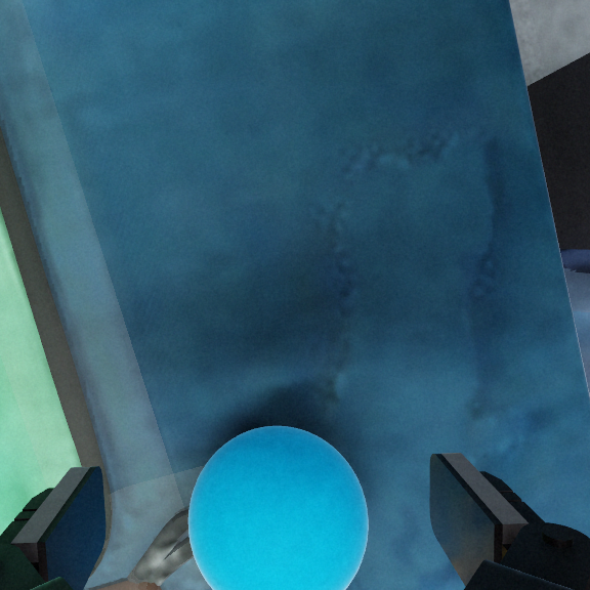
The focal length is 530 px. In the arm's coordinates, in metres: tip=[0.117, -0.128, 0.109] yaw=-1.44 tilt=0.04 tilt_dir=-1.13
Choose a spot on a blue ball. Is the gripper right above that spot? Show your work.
Blue ball: at (284, 477)
Where the gripper would land: (260, 438)
Error right in the image ≈ 0.006 m
Error up in the image ≈ -0.007 m
Image right, in the arm's axes = (cos(yaw), sin(yaw)) = (cos(-1.44), sin(-1.44)) = (0.130, -0.991)
Image up, in the arm's axes = (-sin(yaw), cos(yaw)) = (0.991, 0.130)
Move = error right × image right + error up × image up = 0.006 × (0.130, -0.991) + (-0.007) × (0.991, 0.130) = (-0.006, -0.007) m
Goal = tip + move = (0.117, -0.128) + (-0.006, -0.007) = (0.111, -0.135) m
Length of the move = √((-0.006)² + (-0.007)²) = 0.009 m
Lined up (within 0.02 m)? 0.009 < 0.02, so yes
